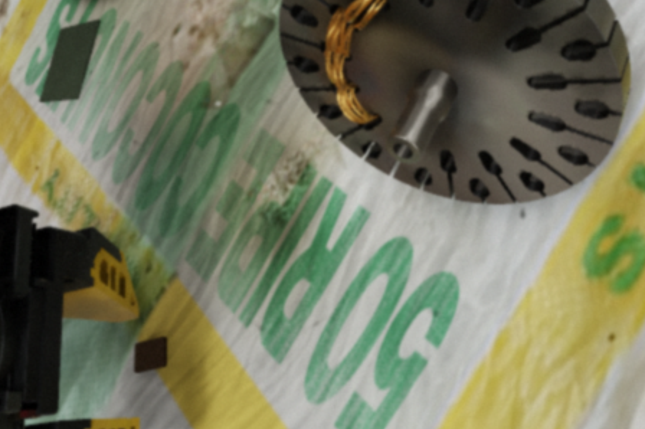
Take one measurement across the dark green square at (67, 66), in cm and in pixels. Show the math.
Physical size ≈ 5.7 cm
Endpoints: (58, 100), (81, 23)
Size in pixels = √((81 − 58)² + (100 − 23)²) = 80 px
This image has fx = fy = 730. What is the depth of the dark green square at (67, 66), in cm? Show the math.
Distance from the camera = focal length × physical size / size in pixels = 730 × 5.7 / 80 = 52.0 cm
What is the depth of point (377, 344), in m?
0.31
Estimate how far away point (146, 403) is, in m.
0.39
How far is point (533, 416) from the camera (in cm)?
26.8
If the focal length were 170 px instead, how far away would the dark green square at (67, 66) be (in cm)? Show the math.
Distance from the camera = focal length × physical size / size in pixels = 170 × 5.7 / 80 = 12.1 cm
